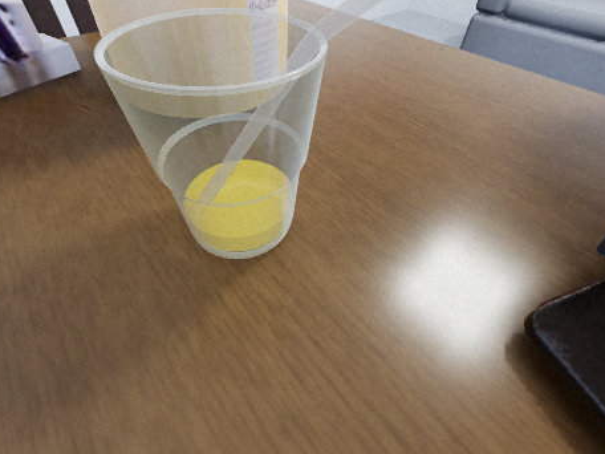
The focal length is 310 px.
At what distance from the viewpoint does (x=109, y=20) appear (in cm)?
19.9

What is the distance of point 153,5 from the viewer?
181 mm

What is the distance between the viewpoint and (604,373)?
0.437 ft

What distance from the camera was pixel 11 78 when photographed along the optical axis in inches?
10.17

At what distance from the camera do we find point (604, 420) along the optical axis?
0.128 m

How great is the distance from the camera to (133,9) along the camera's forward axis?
18.5 cm

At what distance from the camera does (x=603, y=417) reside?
12.8cm
